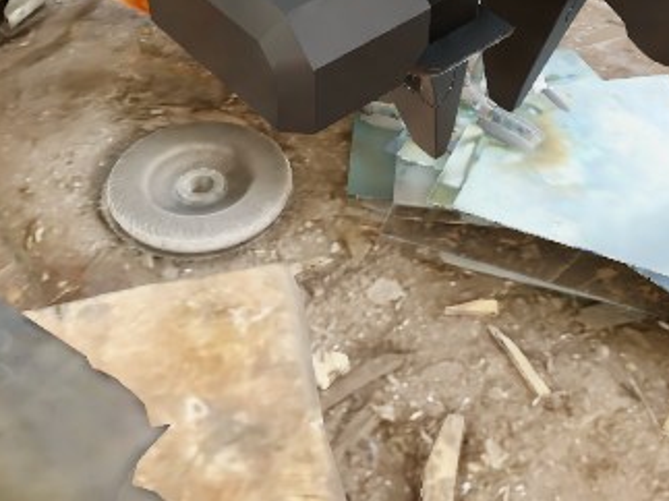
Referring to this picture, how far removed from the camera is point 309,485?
13.70 inches

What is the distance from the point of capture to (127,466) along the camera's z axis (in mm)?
362

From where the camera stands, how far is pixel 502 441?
43.7cm

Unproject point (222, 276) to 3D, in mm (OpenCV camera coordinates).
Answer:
(-46, 11, 426)

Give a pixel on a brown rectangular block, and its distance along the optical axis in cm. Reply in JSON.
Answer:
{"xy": [243, 352], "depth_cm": 39.3}

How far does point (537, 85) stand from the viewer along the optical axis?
1.793 feet

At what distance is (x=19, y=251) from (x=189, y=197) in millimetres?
89

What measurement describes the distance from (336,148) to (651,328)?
0.201m

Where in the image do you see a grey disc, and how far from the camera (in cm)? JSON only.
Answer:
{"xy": [170, 174], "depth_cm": 55.6}

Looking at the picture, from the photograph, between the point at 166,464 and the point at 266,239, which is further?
the point at 266,239

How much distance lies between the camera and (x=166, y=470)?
35.9 centimetres

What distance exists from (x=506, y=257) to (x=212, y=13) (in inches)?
12.17

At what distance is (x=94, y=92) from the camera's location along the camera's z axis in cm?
62.4

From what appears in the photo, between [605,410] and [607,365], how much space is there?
24 mm

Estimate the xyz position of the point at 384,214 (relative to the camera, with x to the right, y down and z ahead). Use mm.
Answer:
(26, -19, 536)

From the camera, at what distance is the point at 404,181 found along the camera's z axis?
1.722ft

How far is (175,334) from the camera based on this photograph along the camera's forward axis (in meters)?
0.404
